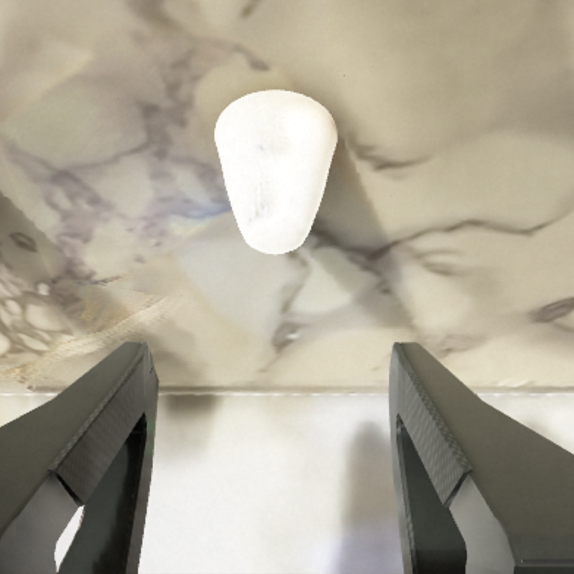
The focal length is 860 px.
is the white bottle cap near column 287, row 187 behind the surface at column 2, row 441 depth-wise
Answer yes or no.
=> Yes.
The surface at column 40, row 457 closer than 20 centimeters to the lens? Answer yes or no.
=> Yes.
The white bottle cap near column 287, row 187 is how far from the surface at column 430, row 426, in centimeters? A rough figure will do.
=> Around 7 centimeters, point to point.
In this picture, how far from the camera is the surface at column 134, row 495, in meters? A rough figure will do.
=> Its depth is about 0.14 meters.
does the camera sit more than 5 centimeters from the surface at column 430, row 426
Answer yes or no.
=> Yes.
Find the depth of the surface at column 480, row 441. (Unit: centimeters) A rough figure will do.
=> 11 centimeters, roughly.
